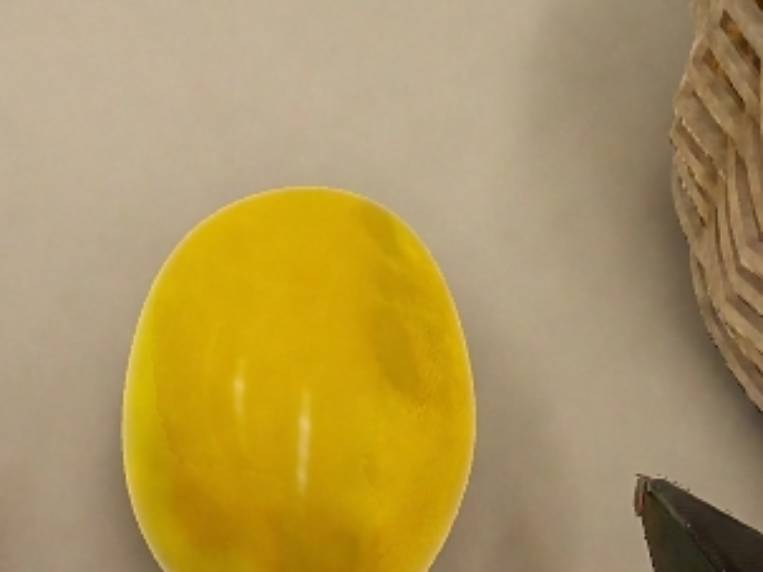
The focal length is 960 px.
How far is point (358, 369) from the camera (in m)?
0.121
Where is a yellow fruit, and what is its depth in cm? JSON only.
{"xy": [237, 437], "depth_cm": 11.6}
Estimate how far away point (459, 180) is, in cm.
20.6
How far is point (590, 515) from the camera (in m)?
0.158
